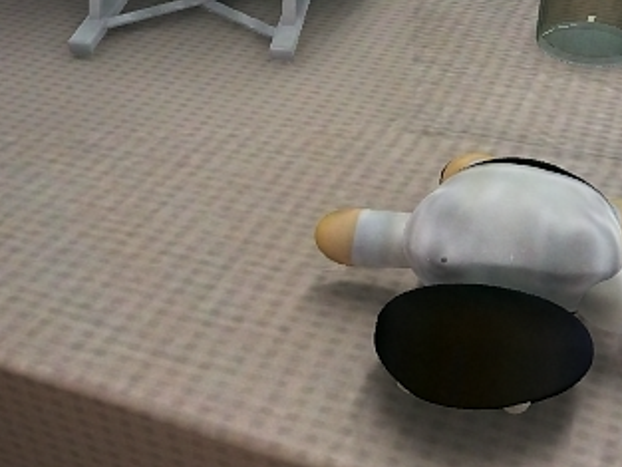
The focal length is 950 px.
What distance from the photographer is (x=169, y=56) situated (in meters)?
0.672

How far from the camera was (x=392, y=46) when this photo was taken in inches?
26.78

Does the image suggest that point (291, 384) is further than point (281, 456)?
Yes

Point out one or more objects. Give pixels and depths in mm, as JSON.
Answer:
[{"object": "folding stand", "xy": [94, 32], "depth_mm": 681}, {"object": "jar", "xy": [607, 12], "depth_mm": 620}]

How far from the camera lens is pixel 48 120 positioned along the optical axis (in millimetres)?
598

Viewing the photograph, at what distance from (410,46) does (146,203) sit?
25.4 centimetres

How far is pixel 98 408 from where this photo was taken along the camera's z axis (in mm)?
405

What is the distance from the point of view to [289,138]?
0.574 metres

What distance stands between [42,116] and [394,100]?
0.218m

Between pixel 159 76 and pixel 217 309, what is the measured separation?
25.2cm

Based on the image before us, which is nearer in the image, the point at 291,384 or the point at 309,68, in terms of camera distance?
the point at 291,384

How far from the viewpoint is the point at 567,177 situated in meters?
0.389

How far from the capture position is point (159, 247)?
1.590 ft

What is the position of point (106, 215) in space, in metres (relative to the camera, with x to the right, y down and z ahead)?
(-0.107, -0.009, 0.510)

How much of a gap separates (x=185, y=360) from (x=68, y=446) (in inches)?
2.80

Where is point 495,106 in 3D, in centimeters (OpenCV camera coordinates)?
(11.7, -8.1, 60.3)

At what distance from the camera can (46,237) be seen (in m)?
0.494

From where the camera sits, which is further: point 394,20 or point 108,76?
point 394,20
